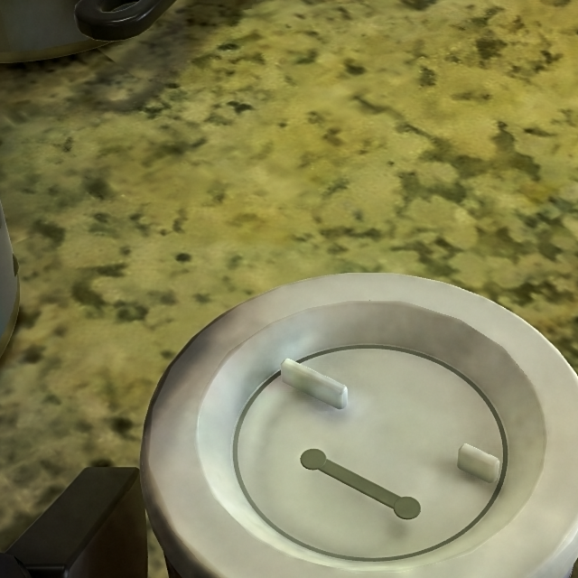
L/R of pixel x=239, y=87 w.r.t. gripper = left
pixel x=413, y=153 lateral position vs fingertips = right 1.4 cm
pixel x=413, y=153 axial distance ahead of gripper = 20.5 cm
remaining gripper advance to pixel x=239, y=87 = 23.8 cm
